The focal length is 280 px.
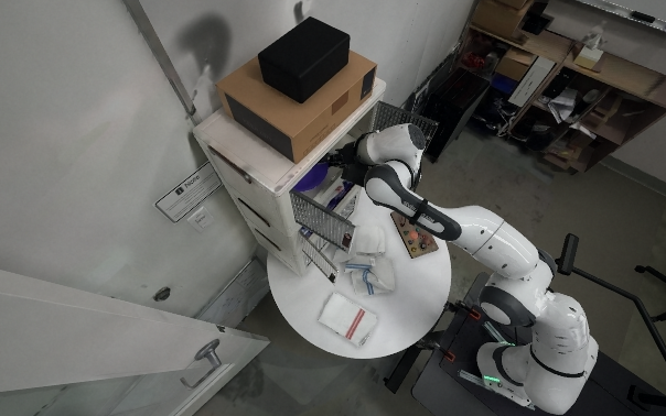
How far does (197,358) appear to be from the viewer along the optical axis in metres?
0.951

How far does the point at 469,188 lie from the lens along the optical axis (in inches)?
98.64

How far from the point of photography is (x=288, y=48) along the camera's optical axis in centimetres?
60.4

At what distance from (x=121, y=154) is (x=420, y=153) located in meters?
0.704

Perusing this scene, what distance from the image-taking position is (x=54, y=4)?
417mm

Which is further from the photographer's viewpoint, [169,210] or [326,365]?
[326,365]

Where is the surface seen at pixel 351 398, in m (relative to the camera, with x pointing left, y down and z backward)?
(-0.111, 1.190, -1.777)

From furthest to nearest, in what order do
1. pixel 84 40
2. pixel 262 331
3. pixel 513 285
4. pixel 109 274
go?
pixel 262 331 > pixel 109 274 > pixel 513 285 > pixel 84 40

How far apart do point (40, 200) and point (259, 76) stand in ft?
1.710

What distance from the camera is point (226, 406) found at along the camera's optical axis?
5.691 ft

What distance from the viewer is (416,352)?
5.913 ft

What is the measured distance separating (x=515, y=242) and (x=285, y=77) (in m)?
0.606

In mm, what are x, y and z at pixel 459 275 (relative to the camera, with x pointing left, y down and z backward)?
(-942, 505, -2154)

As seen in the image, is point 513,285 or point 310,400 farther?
point 310,400

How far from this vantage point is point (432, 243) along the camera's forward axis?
1.448 meters

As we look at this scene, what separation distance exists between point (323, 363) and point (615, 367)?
4.693ft

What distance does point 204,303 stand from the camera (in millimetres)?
1426
